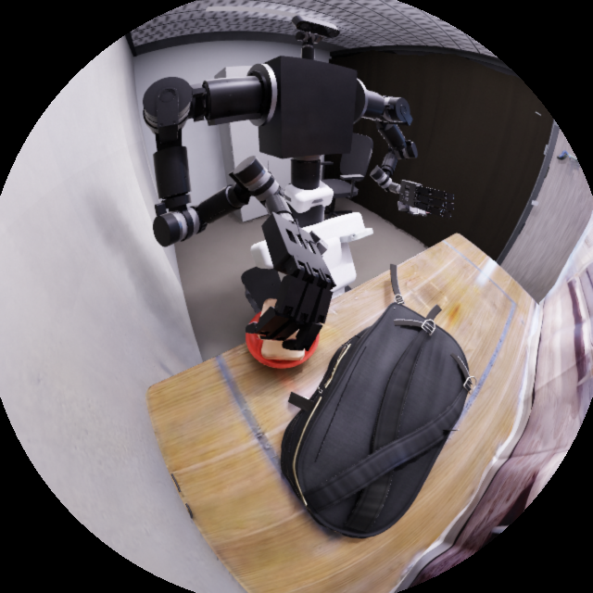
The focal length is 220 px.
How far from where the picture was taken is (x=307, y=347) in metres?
0.380

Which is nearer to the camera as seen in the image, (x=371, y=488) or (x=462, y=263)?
(x=371, y=488)

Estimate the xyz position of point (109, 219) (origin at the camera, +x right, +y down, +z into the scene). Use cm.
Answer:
(-64.0, -26.5, 50.9)

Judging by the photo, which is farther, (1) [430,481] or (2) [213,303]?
(2) [213,303]

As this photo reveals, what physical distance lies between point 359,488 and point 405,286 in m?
0.581

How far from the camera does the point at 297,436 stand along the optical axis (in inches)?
13.07

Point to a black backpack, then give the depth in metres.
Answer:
(396,427), 0.314 metres

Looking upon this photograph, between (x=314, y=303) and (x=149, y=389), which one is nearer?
(x=314, y=303)

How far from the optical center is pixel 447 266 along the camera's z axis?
716mm

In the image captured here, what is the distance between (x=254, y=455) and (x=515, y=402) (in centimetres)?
72.8

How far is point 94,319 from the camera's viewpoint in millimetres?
308

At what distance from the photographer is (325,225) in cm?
84.2

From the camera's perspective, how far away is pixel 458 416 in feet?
1.001

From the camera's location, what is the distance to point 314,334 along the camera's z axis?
372mm

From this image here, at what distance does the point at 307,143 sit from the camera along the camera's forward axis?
56.7cm

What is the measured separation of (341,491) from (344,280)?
0.813 metres

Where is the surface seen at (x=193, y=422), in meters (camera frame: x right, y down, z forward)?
(-0.222, 0.272, 0.371)

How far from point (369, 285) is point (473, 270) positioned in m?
0.552
